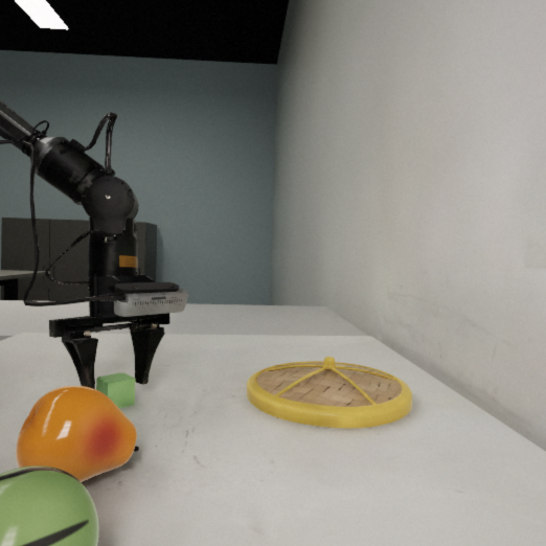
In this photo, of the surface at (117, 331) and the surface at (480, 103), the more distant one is the surface at (117, 331).
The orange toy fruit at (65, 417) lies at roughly 32.5 cm from the camera.
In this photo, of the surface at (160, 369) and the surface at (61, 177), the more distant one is the surface at (160, 369).
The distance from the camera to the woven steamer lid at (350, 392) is 51.9 cm.
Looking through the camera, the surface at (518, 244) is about 49.1 cm away.
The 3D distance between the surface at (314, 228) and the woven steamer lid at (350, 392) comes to 143.9 cm.
